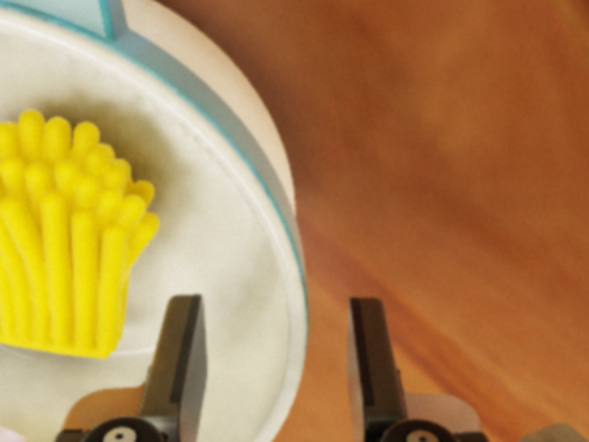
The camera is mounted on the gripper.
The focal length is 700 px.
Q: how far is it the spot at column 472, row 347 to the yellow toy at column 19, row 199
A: 0.134 meters
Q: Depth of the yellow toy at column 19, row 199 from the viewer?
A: 0.158 meters
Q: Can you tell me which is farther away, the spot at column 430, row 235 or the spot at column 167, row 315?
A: the spot at column 430, row 235
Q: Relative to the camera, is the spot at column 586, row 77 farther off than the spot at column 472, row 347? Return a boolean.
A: false
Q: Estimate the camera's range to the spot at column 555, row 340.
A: 0.207 meters
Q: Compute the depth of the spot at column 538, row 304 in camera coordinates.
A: 0.201 meters
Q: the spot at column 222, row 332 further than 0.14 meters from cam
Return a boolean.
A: true
